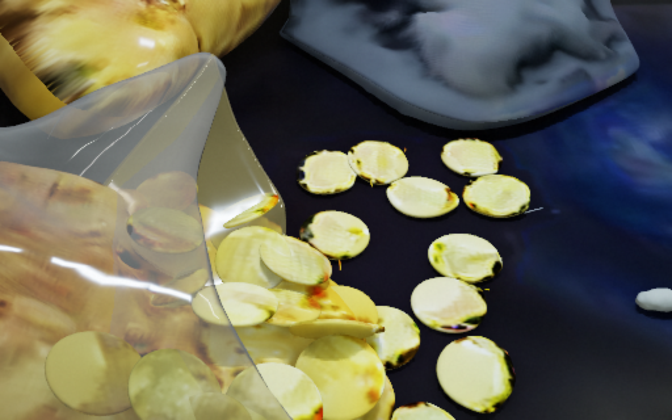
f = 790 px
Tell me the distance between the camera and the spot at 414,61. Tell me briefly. Somewhere near 46.6 cm.
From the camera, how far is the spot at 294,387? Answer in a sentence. It's 26.6 cm away.
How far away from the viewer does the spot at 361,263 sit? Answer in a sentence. It's 36.2 cm away.
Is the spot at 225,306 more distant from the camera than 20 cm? Yep.
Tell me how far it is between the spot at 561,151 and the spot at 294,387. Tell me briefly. Around 24.0 cm, point to point.
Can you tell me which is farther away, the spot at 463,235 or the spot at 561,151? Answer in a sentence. The spot at 561,151 is more distant.
